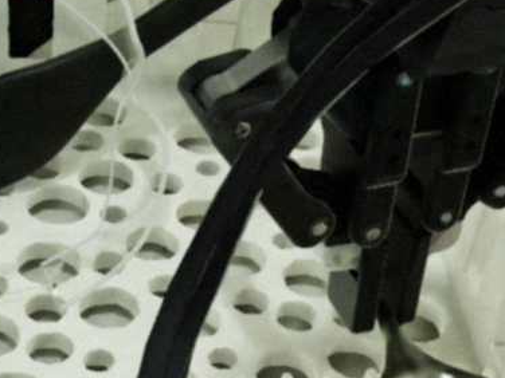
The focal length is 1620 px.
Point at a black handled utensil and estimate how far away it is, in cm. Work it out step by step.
Pixel: (4, 122)
Edge pixels: (9, 72), (60, 151)
Span in the image = √((60 - 9)² + (151 - 72)²) = 94 px
Real span ≈ 3.8 cm
Distance = focal length × real span / span in the image = 1620 × 3.8 / 94 = 65.5 cm
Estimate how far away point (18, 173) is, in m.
0.63
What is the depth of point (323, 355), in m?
0.60
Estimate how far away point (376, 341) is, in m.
0.61
